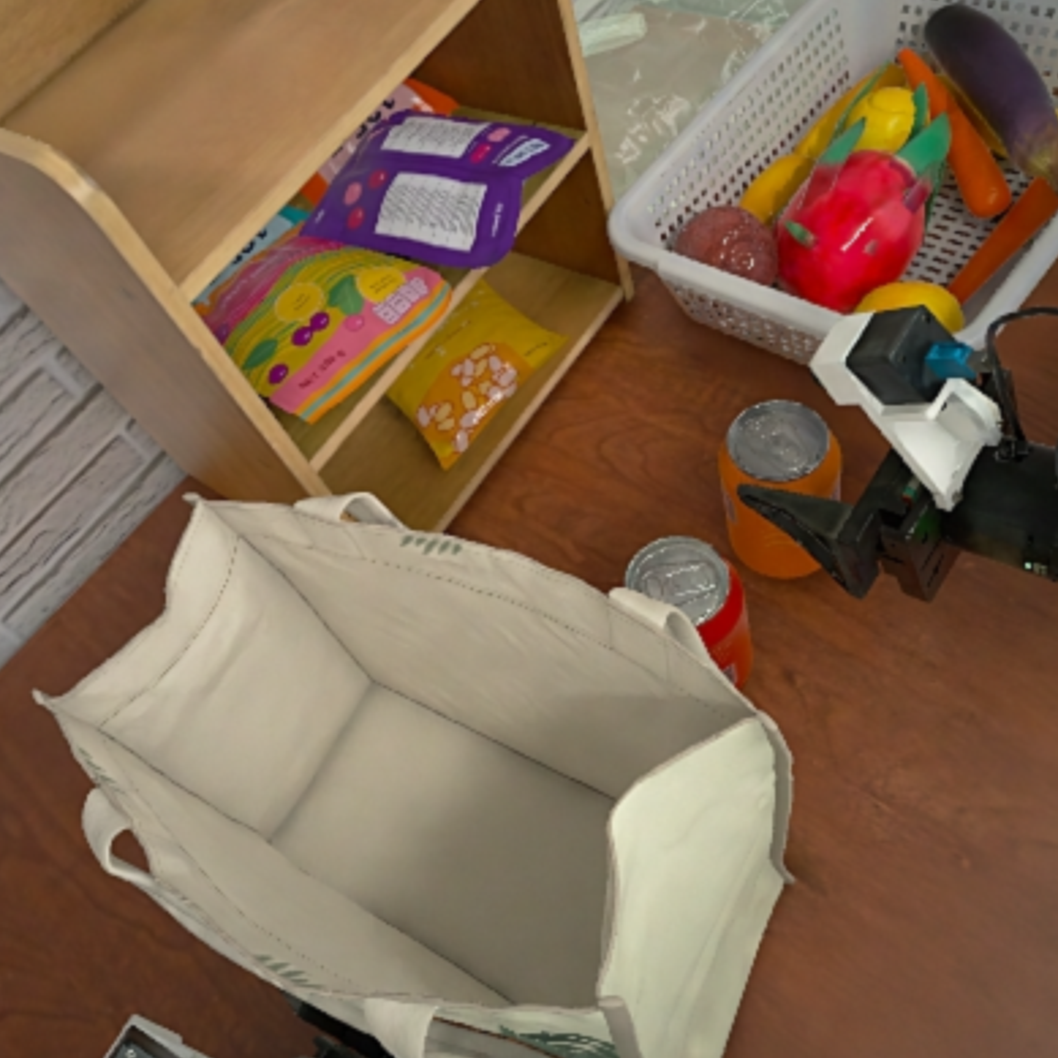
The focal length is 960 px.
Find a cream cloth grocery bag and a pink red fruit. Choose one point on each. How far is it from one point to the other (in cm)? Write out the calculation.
Cream cloth grocery bag: pixel (534, 879), depth ≈ 55.3 cm
Pink red fruit: pixel (863, 227), depth ≈ 63.2 cm
Difference across the image ≈ 45.6 cm
Depth difference = 63.2 - 55.3 = 7.9 cm
Distance = √(difference across the image² + depth difference²) = √(45.6² + 7.9²) = 46.3 cm
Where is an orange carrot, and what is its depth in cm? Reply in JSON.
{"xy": [972, 153], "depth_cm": 69.2}
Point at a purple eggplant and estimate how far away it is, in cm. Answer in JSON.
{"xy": [1021, 96], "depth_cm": 64.6}
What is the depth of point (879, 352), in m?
0.386
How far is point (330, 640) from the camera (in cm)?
59.8
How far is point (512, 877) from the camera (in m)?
0.557
